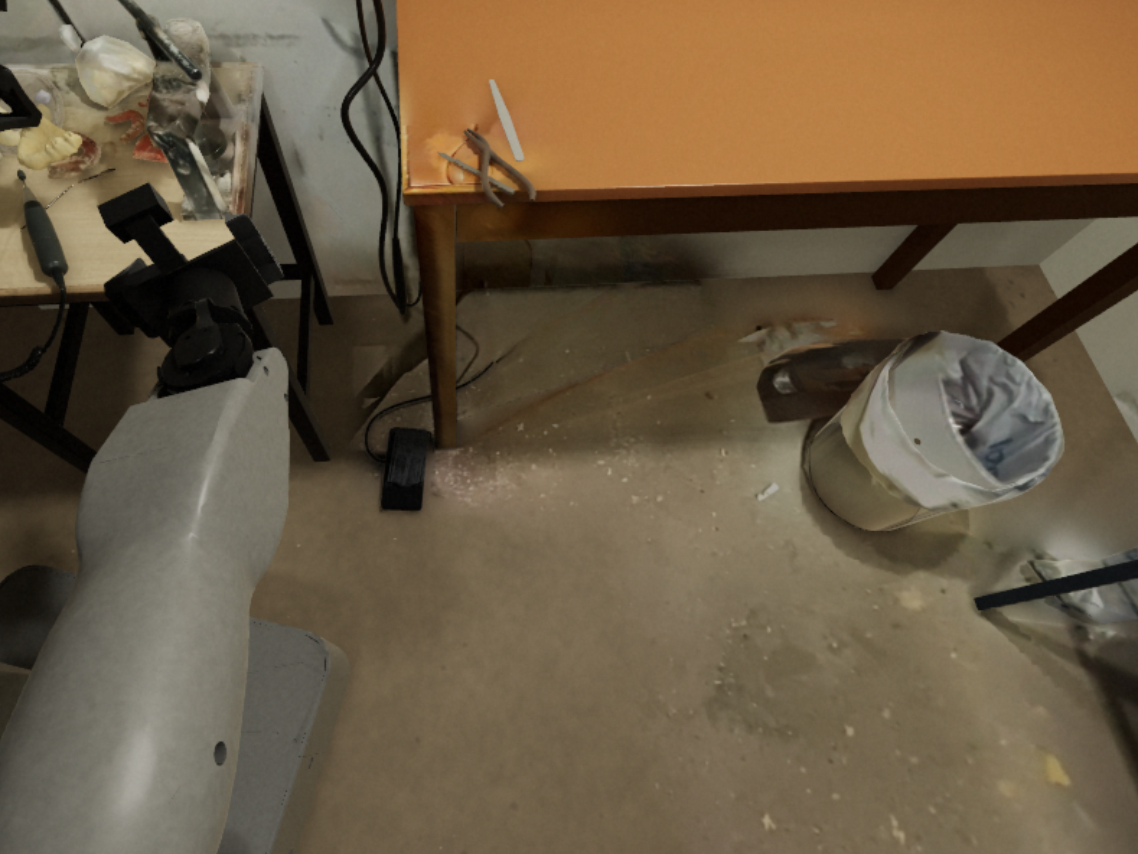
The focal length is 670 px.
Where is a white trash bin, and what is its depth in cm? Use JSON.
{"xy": [975, 440], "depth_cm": 123.6}
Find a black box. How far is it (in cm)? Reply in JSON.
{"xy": [410, 485], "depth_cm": 131.0}
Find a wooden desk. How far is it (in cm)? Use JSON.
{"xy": [713, 62], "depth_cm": 83.0}
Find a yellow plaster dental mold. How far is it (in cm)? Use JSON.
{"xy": [38, 150], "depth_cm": 71.8}
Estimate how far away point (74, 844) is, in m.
0.265
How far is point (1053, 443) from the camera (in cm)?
110.6
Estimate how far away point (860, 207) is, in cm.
82.1
